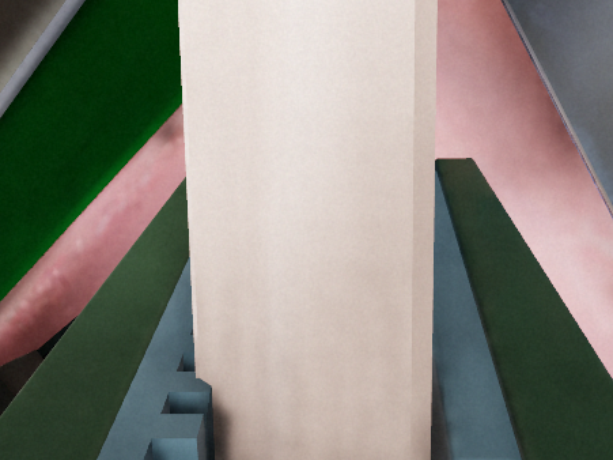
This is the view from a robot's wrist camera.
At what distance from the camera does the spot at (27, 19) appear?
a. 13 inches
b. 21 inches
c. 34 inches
b
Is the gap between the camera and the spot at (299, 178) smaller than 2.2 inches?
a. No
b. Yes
b
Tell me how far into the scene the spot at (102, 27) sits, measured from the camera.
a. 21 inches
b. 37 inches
a
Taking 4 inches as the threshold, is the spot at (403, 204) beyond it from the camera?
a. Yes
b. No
b
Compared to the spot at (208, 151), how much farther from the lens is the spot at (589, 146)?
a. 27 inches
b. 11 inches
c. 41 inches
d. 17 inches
b
